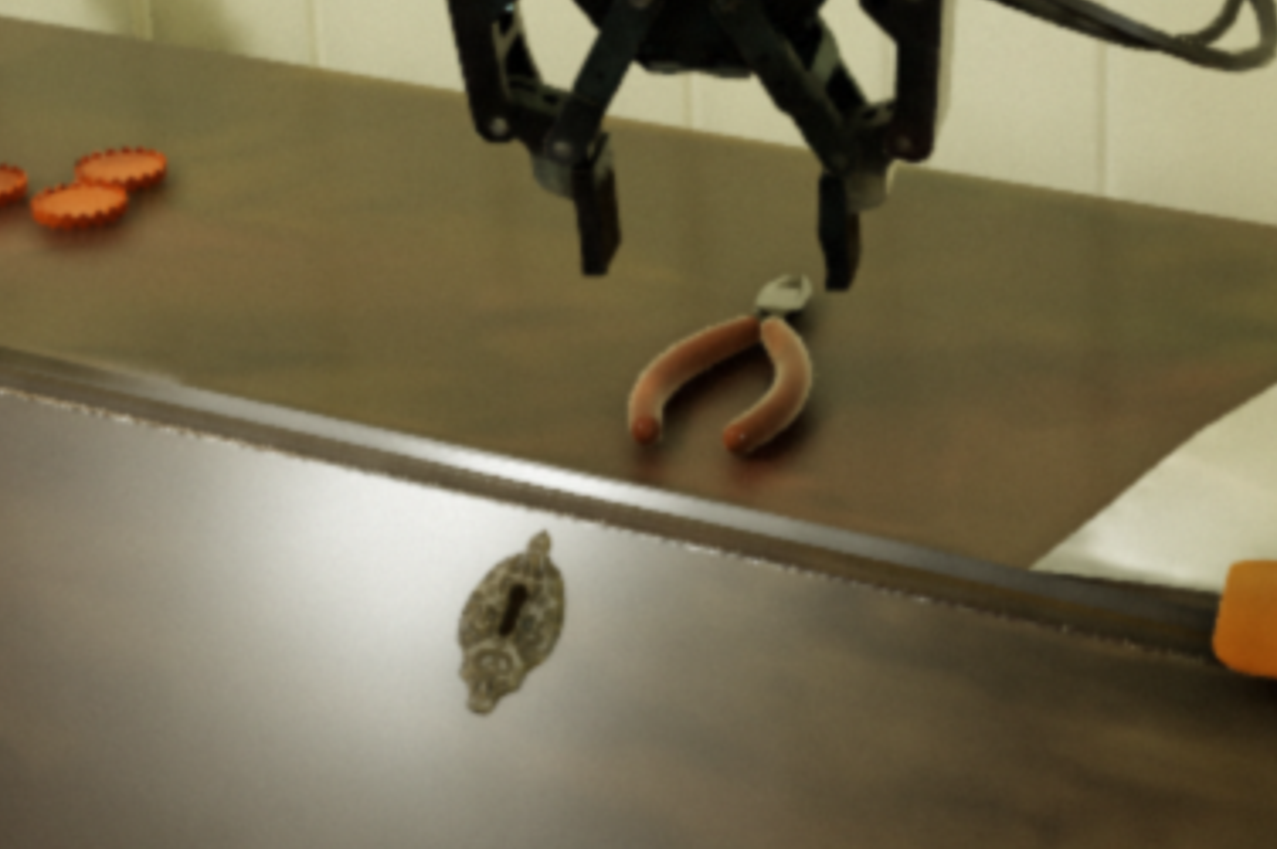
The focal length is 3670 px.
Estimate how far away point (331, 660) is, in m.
1.040
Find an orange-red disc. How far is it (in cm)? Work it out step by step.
Position in the image: (103, 202)
Opposite edges: (34, 214), (125, 196)
Size in the image = √((125 − 34)² + (214 − 196)²) = 93 px
Real size ≈ 3.2 cm
Depth = focal length × real size / size in the image = 3670 × 3.2 / 93 = 126.3 cm
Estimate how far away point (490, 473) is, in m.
1.061
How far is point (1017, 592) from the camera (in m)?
0.977
